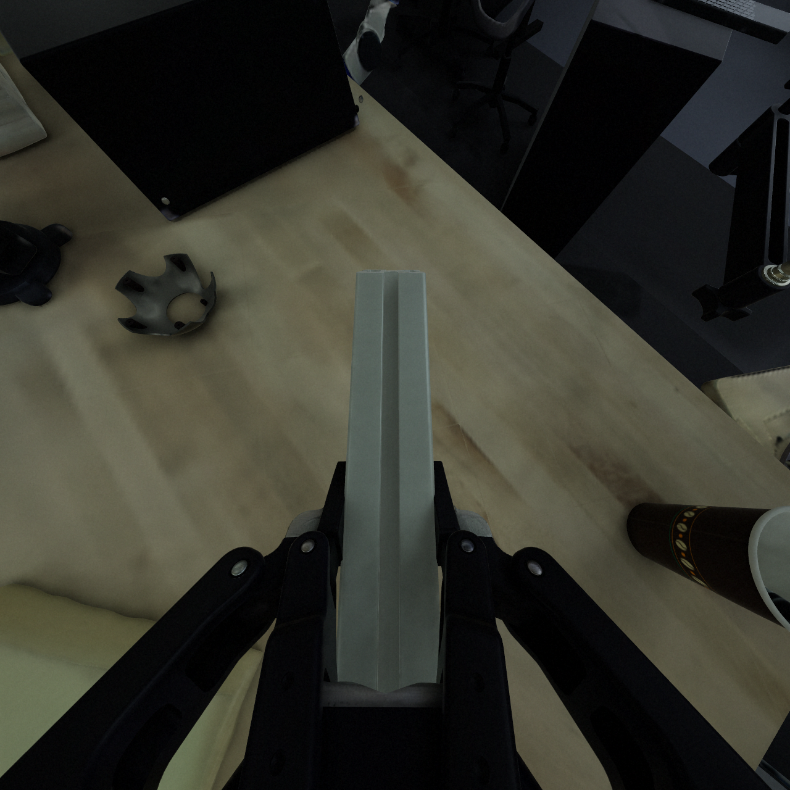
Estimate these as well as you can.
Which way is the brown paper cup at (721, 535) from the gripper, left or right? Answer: Right
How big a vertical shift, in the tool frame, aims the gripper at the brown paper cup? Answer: 9.2 centimetres down
